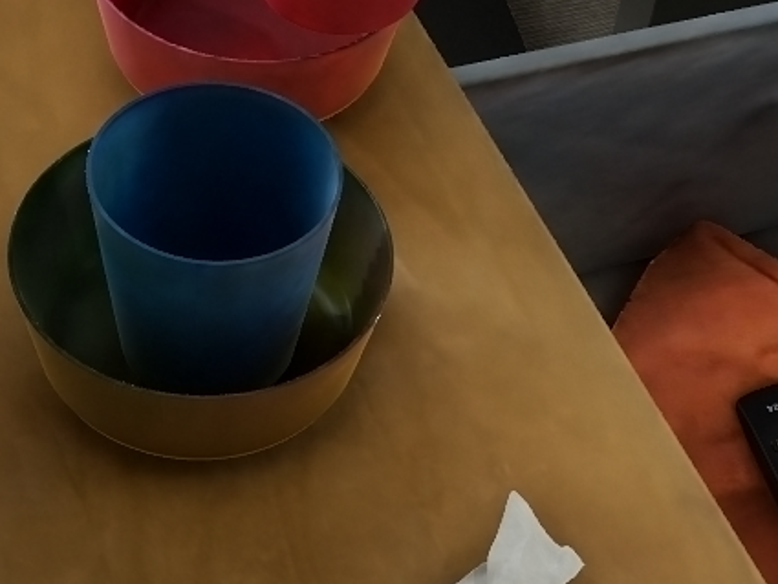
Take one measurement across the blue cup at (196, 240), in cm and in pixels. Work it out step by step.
Physical size: about 7.2 cm
Edges: (102, 260), (334, 213)
Apparent size = sqrt((334 - 102)^2 + (260 - 213)^2) = 237 px
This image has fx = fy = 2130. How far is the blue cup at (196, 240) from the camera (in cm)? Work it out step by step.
Distance = focal length * physical size / apparent size = 2130 * 7.2 / 237 = 64.7 cm
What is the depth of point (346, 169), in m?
0.702
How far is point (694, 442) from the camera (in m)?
0.962
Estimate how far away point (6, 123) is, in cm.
76.2
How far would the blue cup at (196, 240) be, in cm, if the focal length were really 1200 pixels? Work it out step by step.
Distance = focal length * physical size / apparent size = 1200 * 7.2 / 237 = 36.5 cm
